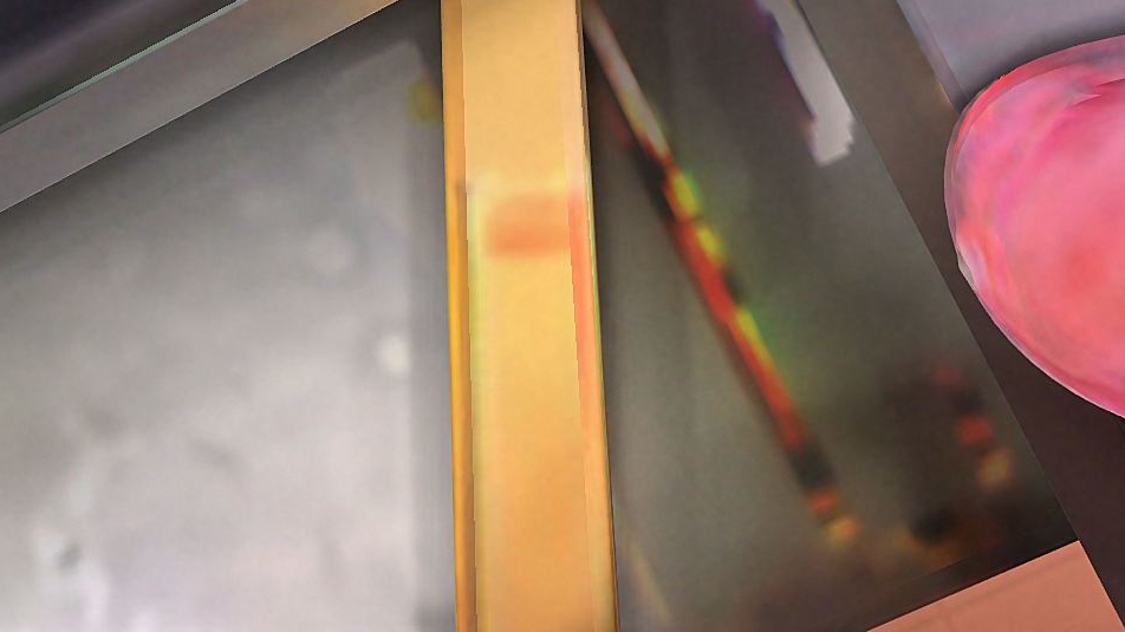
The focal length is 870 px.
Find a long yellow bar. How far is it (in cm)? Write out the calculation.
Location: (513, 476)
Opposite edges: (447, 278), (597, 269)
Size in pixels = √((597 - 447)² + (278 - 269)²) = 150 px
Physical size ≈ 2.9 cm
Distance = focal length · physical size / size in pixels = 870 · 2.9 / 150 = 16.8 cm
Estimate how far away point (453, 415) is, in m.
0.167
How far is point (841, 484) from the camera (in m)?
0.182
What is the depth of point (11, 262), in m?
0.200
